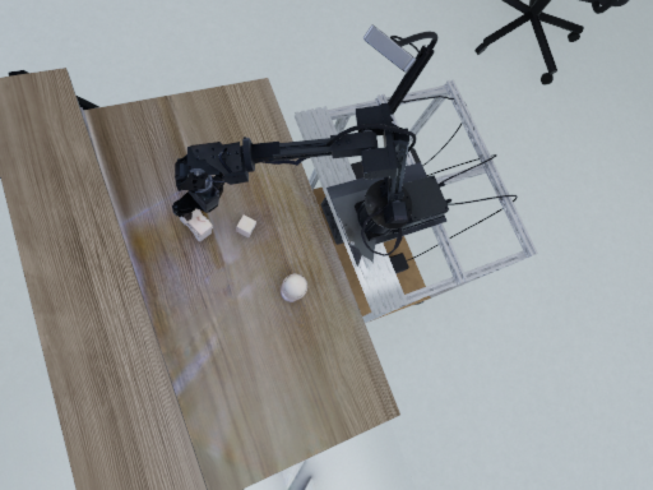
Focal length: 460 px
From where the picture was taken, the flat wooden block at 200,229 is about 87.0 cm away.
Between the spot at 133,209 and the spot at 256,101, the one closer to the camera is the spot at 133,209.
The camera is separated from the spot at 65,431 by 66.3 cm.
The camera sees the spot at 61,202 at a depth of 75.5 cm.
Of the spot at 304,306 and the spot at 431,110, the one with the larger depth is the spot at 431,110.
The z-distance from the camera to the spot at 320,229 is 99.4 cm.
